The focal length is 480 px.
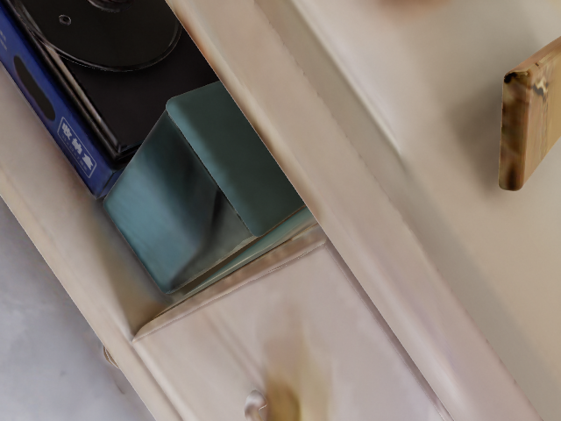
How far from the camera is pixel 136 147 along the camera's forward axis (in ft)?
1.44

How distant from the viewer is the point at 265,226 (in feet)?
1.10

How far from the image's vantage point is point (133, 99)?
443mm

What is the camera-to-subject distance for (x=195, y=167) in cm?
34.8

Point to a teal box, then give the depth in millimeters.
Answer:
(173, 250), 422 millimeters

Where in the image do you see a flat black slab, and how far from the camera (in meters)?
[95,126], 0.426 meters

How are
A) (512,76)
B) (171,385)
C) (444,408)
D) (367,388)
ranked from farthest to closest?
(171,385) > (367,388) > (444,408) > (512,76)

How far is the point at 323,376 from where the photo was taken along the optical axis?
10.63 inches

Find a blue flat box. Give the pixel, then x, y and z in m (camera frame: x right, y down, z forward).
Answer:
(39, 96), at (-0.230, -0.108, 0.454)

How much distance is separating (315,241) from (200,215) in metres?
0.16

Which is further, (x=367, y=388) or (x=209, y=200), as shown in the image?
(x=209, y=200)

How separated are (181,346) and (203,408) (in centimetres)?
6.5

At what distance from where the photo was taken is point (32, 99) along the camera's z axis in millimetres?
466

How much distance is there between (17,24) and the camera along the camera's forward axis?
430 millimetres

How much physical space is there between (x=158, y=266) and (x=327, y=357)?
24.1 cm

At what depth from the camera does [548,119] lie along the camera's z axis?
0.19 metres

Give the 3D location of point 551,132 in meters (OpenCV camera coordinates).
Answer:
(0.115, -0.033, 0.202)

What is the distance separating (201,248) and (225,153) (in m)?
0.09

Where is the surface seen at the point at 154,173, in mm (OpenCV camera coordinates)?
(-102, -30, 386)

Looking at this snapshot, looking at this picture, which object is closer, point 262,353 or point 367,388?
point 367,388
